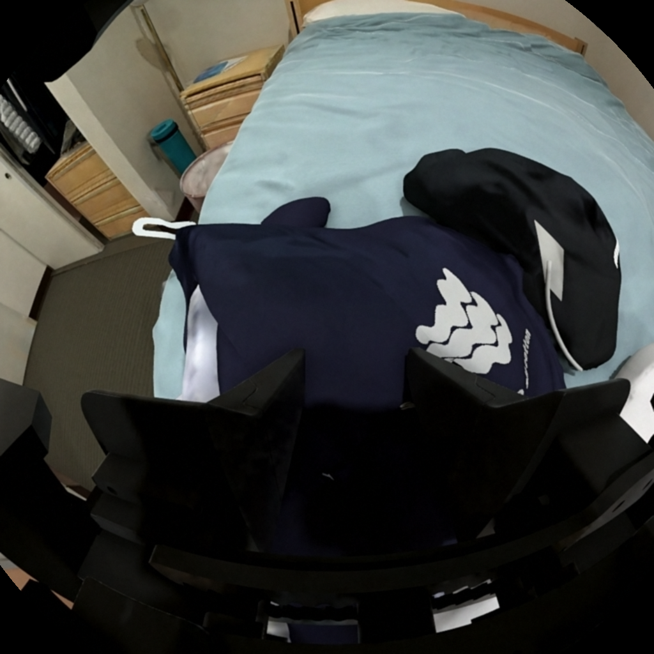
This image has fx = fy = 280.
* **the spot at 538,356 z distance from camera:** 120 mm
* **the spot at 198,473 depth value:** 39 mm
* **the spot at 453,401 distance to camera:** 69 mm
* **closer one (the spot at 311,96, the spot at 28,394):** the spot at 28,394
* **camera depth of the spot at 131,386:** 1113 mm
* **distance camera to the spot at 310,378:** 105 mm
